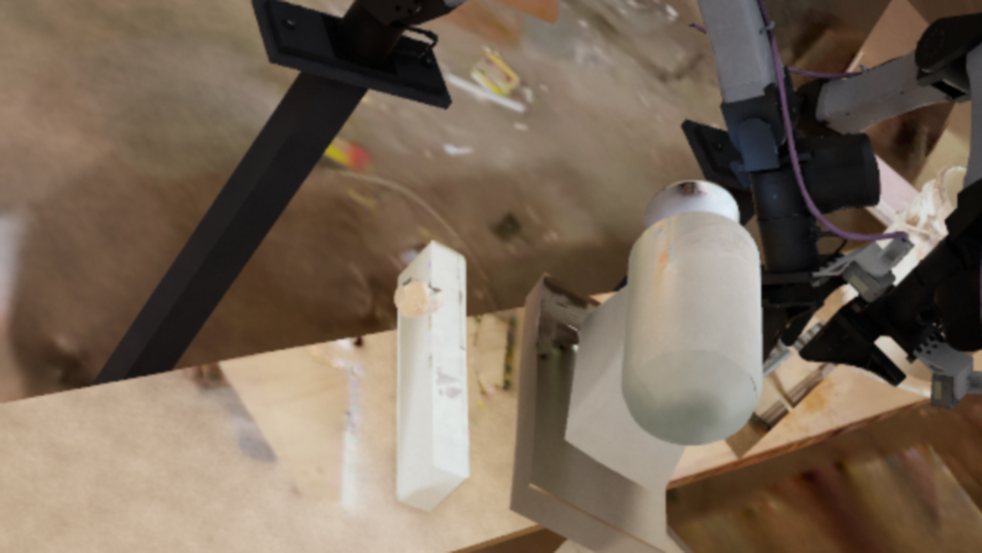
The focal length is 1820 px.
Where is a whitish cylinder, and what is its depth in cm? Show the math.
Location: (696, 260)
Opposite edges: (550, 529), (724, 189)
Size in pixels = sqrt((724 - 550)^2 + (529 - 189)^2) = 382 px
Actual size: about 37.5 cm
Depth = focal length * actual size / size in pixels = 1820 * 37.5 / 382 = 178.7 cm
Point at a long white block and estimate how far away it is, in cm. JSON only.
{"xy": [437, 454], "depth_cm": 152.8}
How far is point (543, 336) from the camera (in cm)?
176.1
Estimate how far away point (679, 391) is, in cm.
155.0
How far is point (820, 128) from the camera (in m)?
2.234
